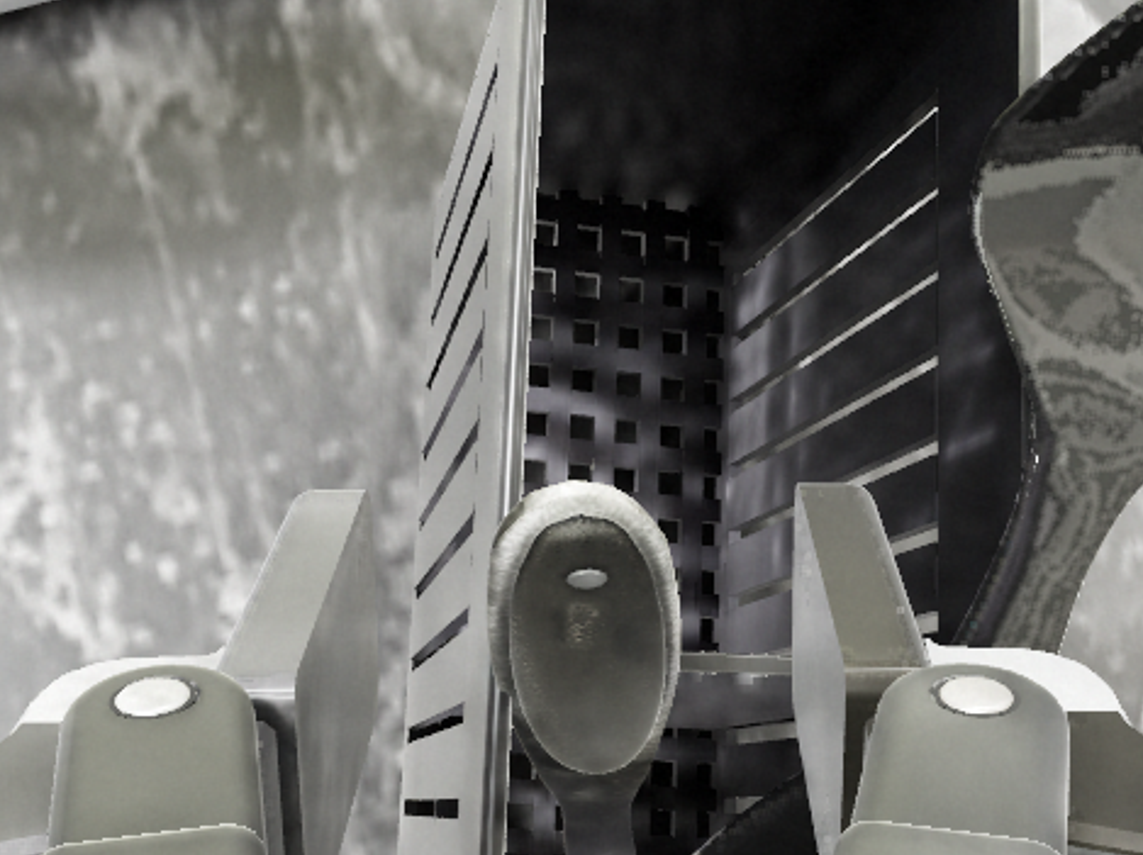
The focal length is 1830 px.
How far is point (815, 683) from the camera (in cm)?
14.2
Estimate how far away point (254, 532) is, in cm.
29.0
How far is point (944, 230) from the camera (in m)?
0.227
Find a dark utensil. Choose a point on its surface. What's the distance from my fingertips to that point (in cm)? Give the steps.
Where the fingertips would meet: pixel (581, 584), depth ≈ 16.2 cm
Dark utensil: pixel (610, 702), depth ≈ 18.1 cm
Forward = object depth - fingertip depth = 18.1 - 16.2 = 1.9 cm
Right of the fingertips ≈ 0.2 cm
Down from the fingertips ≈ 1.3 cm
Total distance = √(forward² + right² + down²) = √(1.9² + 0.2² + 1.3²) = 2.3 cm
